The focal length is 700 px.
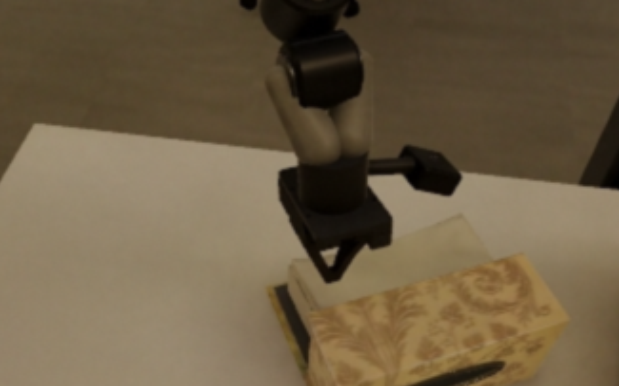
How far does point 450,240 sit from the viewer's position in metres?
0.781

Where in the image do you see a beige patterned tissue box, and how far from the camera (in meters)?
(360,379), 0.616 meters

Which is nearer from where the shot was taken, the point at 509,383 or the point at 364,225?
the point at 364,225

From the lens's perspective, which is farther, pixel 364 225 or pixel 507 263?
pixel 507 263

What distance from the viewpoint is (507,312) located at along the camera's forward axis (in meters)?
0.673

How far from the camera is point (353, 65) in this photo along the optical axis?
1.752ft

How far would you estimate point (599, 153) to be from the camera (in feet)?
4.130

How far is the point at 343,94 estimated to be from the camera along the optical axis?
54.2cm

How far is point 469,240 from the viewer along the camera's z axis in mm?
778

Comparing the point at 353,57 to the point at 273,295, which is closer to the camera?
the point at 353,57

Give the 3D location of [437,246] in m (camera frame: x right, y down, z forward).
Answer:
(0.139, 0.059, 0.778)

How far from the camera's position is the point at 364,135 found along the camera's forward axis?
21.64 inches

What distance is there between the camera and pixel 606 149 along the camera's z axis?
1.223 meters

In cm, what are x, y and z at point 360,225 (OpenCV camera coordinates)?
(4.1, 2.6, 55.9)

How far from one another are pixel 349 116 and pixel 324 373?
26.5 centimetres

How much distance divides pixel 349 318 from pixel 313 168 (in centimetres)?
18.0

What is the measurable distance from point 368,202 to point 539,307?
219mm

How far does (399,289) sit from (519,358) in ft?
0.455
